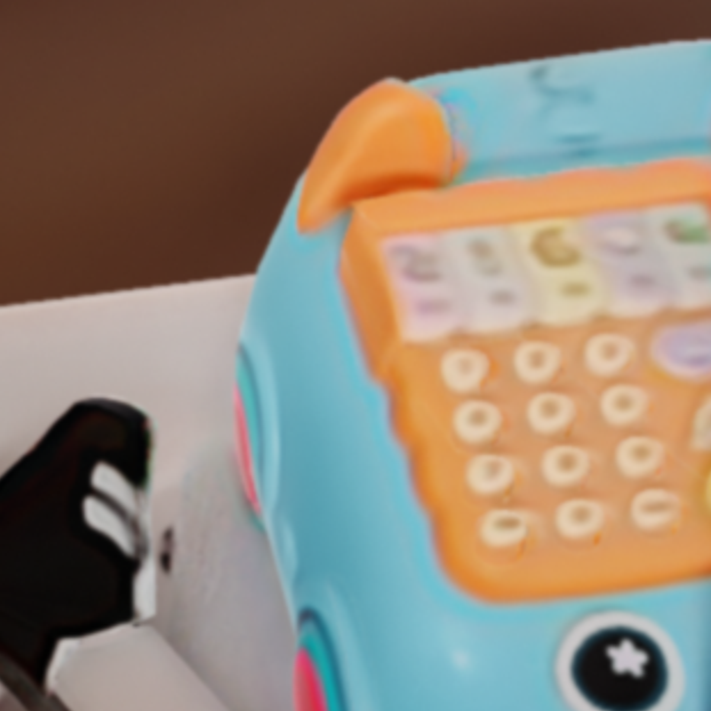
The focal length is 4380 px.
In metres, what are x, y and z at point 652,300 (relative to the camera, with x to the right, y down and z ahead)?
(0.057, -0.011, 0.846)

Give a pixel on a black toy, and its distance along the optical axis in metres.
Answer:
(33, 554), 0.858 metres

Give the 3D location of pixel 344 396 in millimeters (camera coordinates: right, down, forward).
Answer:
(-2, 8, 847)

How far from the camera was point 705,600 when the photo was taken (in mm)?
812

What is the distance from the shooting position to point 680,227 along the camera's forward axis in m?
0.85

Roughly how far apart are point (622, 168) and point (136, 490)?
4.52 inches

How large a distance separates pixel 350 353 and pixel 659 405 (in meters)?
0.06

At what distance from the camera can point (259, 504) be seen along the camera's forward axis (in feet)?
2.90

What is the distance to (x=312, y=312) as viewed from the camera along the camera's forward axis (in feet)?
2.83

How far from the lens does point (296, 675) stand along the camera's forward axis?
0.85 metres

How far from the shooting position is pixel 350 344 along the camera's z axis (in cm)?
85.0

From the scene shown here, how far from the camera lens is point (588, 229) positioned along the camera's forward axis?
0.85 m

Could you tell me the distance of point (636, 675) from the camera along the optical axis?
2.654 feet

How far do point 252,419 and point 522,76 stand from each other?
0.09 meters
